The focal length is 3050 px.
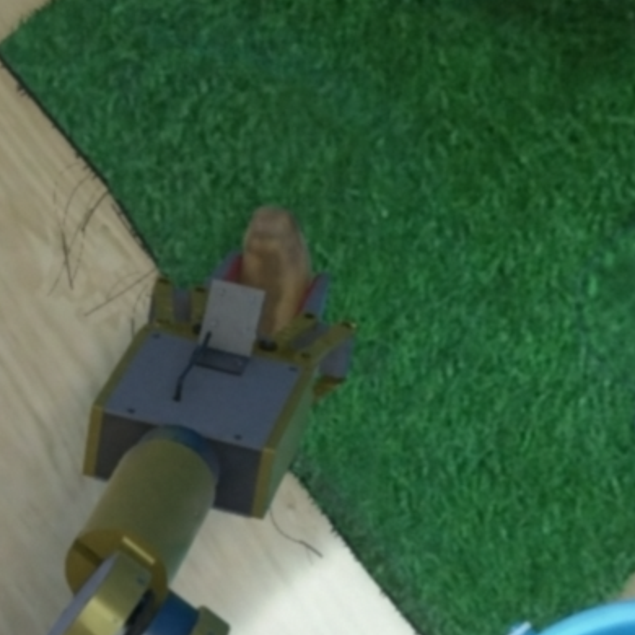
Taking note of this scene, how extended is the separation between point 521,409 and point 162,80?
0.286 meters

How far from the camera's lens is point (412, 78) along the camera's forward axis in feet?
5.879

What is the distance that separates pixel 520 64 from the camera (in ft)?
5.887

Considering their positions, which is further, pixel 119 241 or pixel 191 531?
pixel 119 241

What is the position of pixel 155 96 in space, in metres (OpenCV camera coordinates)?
(-0.095, -0.130, 1.788)

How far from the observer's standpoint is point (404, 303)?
1.774 meters

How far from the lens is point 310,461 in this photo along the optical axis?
1.762 metres

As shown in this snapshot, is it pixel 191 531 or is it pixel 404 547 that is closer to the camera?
pixel 191 531

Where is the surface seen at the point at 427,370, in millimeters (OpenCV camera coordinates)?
(64, 31, 1771)

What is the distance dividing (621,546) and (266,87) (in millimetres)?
339

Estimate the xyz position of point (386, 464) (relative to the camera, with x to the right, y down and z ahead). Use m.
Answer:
(0.040, 0.085, 1.765)

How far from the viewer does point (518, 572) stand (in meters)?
1.758

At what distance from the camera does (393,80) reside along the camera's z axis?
5.877 ft

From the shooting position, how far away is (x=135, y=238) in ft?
5.842

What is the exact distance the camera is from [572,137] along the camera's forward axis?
1787 mm

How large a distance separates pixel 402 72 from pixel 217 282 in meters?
0.320

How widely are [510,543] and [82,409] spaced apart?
260 millimetres

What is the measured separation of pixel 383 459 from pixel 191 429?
33.1 cm

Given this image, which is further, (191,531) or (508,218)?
(508,218)

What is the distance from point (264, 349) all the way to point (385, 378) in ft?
0.796

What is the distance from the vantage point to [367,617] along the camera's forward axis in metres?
1.757
